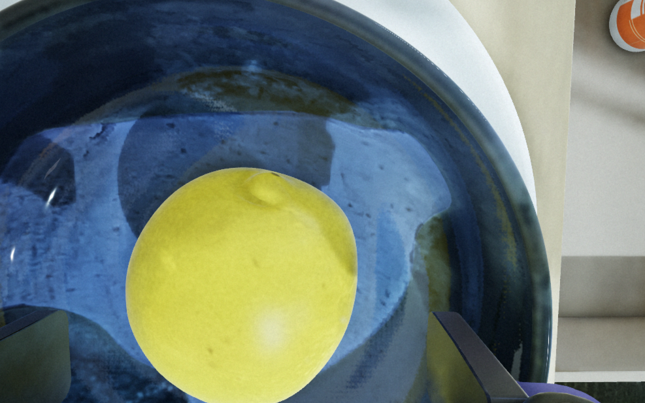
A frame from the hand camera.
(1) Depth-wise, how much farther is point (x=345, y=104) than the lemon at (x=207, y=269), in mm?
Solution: 39 mm behind.
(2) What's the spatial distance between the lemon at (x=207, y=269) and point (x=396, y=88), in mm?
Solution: Somewhere around 68 mm.
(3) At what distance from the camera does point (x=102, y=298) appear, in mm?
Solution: I'd say 151 mm.
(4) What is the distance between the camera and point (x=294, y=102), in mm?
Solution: 137 mm.
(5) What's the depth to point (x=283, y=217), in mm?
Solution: Somewhere near 100 mm.
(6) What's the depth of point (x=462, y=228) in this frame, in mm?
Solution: 127 mm.
